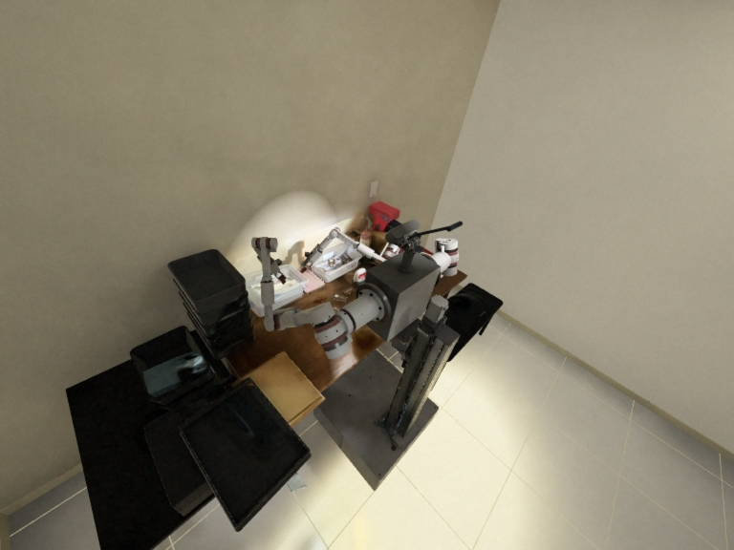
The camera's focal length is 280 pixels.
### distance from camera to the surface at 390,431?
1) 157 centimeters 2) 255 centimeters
1

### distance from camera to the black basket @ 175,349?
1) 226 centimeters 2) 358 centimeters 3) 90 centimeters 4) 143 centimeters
4

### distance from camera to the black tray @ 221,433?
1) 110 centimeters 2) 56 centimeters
1

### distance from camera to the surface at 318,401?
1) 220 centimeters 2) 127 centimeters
2

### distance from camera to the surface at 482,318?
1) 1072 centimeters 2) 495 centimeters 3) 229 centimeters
3

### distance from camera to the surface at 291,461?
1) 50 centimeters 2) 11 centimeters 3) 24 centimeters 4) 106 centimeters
4

